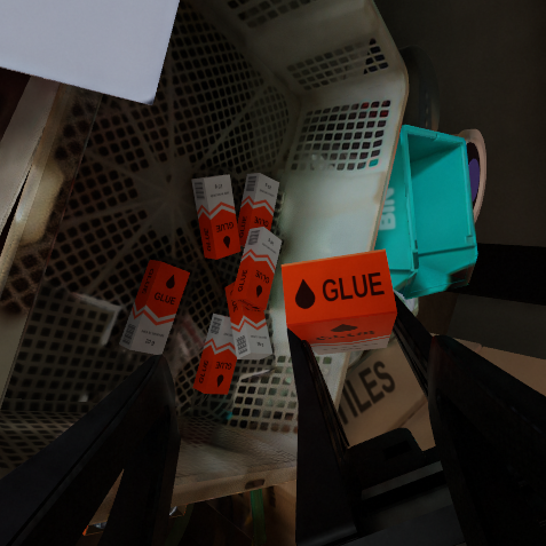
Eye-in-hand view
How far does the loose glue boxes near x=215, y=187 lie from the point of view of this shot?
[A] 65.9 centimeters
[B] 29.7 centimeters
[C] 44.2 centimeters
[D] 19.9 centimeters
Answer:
[C]
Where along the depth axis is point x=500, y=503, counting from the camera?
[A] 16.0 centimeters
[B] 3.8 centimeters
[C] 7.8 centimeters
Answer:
[C]
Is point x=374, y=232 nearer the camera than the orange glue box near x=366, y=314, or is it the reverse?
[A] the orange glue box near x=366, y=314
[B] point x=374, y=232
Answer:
[A]
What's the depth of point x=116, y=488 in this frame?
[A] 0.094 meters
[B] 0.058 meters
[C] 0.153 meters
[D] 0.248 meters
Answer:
[D]
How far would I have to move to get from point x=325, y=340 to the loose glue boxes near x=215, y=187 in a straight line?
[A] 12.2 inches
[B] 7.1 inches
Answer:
[A]
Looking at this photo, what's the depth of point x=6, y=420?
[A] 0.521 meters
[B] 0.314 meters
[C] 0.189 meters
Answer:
[B]
